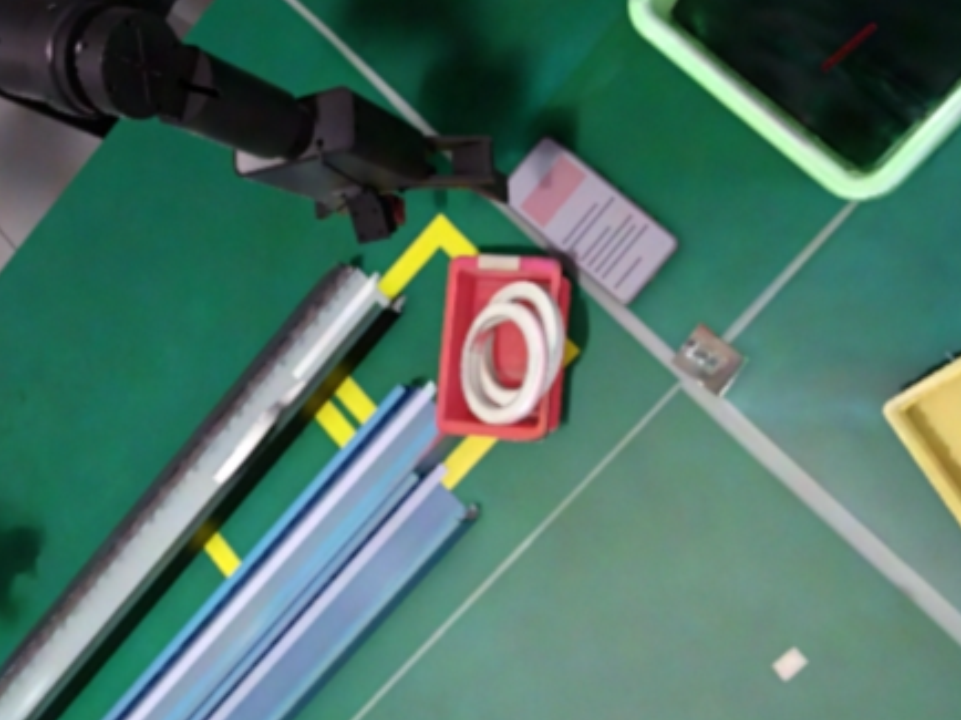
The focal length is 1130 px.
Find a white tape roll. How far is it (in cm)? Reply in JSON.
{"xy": [530, 328], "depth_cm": 91.1}
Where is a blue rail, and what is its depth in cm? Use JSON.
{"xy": [328, 632], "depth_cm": 102.4}
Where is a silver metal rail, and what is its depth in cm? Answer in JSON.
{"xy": [160, 543], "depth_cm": 109.3}
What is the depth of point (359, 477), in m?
1.03
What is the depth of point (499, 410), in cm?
93.2
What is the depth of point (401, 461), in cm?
101.2
